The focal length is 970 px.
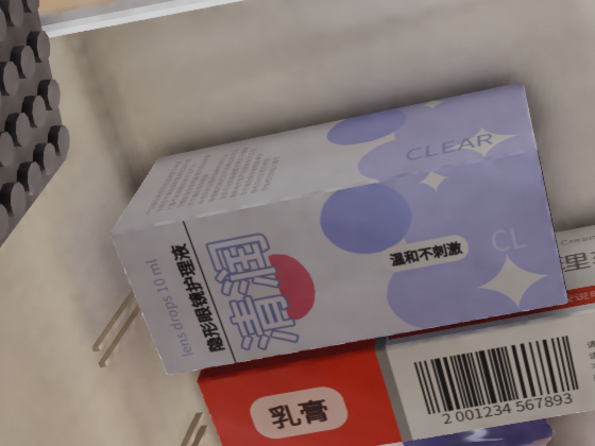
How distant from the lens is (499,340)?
0.195 meters

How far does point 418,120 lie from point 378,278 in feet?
0.114

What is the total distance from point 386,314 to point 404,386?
0.019 m

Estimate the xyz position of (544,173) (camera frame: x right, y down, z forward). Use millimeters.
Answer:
(56, -11, 214)

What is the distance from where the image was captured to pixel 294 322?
198 millimetres

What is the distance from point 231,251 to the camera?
19.2 cm

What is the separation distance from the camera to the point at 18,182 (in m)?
0.092

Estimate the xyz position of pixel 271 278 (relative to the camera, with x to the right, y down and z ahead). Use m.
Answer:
(-0.005, 0.011, 0.194)

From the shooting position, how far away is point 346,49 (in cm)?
20.6

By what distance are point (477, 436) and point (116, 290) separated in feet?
0.296

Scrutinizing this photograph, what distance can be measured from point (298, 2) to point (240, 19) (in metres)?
0.013

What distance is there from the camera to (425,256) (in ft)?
0.612

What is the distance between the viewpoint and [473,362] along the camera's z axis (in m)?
0.199

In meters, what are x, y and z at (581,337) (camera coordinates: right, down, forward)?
(0.057, 0.023, 0.192)

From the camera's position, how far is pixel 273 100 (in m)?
0.215

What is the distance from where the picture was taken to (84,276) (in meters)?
0.209
